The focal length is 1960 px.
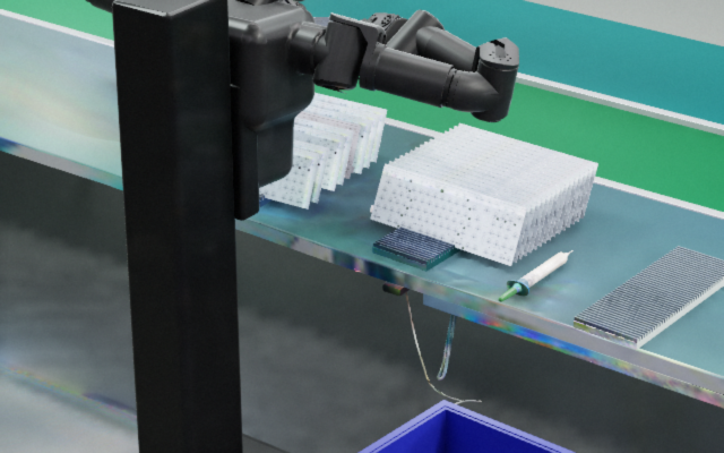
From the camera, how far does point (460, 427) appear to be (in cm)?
298.3

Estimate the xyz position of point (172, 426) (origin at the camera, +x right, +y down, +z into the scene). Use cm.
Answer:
(-38.7, 40.8, 400.4)

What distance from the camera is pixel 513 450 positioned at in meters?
2.930

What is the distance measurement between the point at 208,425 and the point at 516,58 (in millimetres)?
991

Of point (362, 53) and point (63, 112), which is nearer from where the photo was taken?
point (362, 53)

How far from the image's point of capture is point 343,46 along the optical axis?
3772 mm

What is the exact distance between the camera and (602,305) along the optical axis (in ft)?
12.910

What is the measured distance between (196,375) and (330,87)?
0.650m

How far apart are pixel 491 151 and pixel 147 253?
35.51 inches

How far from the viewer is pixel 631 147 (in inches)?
186.27

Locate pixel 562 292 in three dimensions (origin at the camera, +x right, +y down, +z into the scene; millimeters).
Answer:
(413, 136, 4034)

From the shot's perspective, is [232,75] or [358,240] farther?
[358,240]

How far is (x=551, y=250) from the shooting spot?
4207 millimetres

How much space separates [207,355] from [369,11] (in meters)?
1.854

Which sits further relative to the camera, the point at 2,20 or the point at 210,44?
the point at 2,20

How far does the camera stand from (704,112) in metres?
4.897

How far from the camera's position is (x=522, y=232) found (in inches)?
161.96
